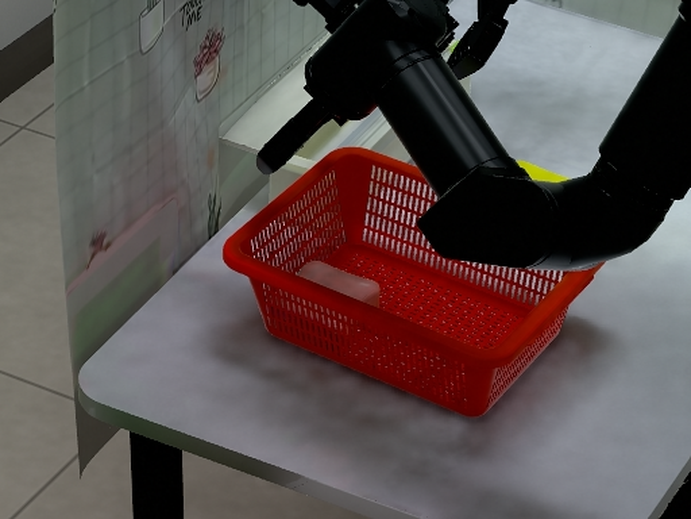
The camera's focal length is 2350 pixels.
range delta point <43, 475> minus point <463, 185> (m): 1.33
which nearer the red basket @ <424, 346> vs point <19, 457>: red basket @ <424, 346>
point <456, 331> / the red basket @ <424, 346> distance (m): 0.18
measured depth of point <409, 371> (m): 2.35
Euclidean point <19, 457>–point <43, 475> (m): 0.06
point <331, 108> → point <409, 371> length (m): 0.31
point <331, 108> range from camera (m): 2.18
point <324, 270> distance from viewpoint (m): 2.43
